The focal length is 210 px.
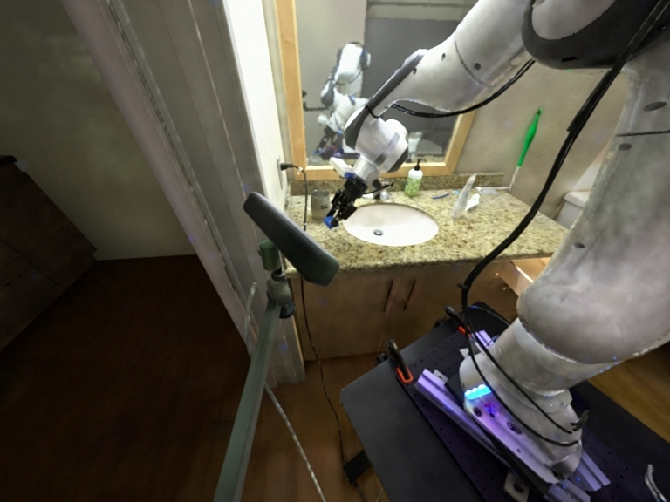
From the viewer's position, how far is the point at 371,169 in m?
0.64

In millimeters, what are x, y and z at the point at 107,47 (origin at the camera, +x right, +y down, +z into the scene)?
(-313, -281, 296)

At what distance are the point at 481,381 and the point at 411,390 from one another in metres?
0.17

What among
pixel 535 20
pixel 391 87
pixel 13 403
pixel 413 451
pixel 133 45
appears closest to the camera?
pixel 535 20

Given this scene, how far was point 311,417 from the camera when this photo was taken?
3.542 ft

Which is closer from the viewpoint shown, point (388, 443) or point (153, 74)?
point (153, 74)

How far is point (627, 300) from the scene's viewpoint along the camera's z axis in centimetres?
20.9

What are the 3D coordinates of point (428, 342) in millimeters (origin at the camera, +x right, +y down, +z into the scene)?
(282, 274, 646)

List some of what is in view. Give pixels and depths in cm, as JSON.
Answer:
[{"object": "green soap pump bottle", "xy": [416, 175], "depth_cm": 105.5}]

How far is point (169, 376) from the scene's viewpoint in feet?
4.00

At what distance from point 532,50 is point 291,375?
1.31 metres

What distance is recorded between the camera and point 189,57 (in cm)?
32.2

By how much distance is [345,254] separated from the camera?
0.77m

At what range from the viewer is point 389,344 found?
0.60 metres

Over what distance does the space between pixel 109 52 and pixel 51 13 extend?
1524mm

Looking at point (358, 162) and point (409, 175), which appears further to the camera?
point (409, 175)

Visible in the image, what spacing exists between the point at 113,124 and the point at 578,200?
2.82 m

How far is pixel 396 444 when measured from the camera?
46.8cm
